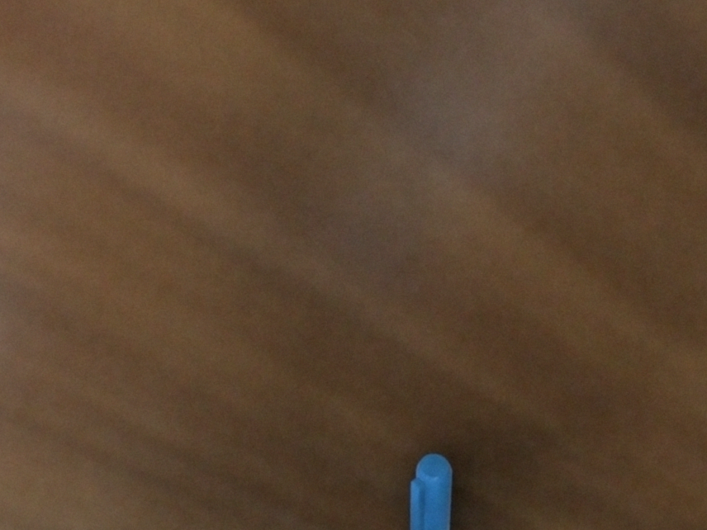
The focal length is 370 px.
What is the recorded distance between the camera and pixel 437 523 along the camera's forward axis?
80 millimetres

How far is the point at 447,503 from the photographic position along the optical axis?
0.080 metres

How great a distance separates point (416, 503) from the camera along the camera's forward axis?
7.9cm

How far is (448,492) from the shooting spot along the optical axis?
80 mm

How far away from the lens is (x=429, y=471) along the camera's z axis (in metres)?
0.080
